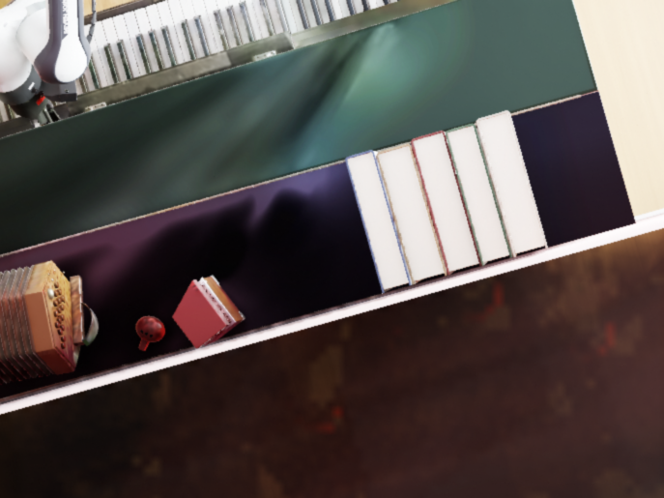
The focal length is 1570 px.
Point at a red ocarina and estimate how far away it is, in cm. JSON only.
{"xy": [146, 331], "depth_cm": 258.5}
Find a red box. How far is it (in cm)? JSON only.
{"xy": [199, 309], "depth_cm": 244.5}
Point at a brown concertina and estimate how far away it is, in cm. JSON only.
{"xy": [10, 311], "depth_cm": 248.9}
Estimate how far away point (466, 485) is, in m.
3.844
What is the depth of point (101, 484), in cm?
398.9
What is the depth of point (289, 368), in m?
3.906
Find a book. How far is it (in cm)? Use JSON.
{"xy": [521, 214], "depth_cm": 221.3}
